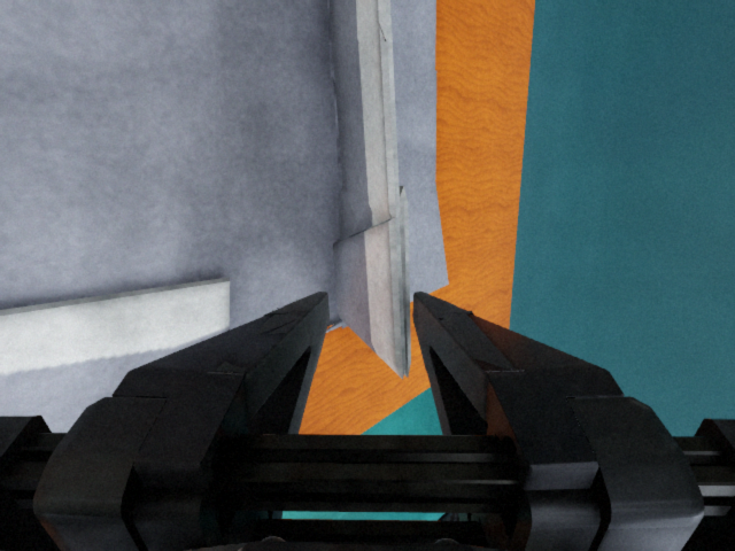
Of the two, pixel (453, 346) and pixel (91, 272), which one is farther back?
Pixel (91, 272) is farther.
Which sits further from the lens, pixel (207, 542) or pixel (451, 207)?
Pixel (451, 207), by depth.
does pixel (486, 125) sit closer to the lens than pixel (628, 136) does
yes
Guess how far pixel (377, 121) is from the lens. In cm, please.
Estimated at 15.9 centimeters.
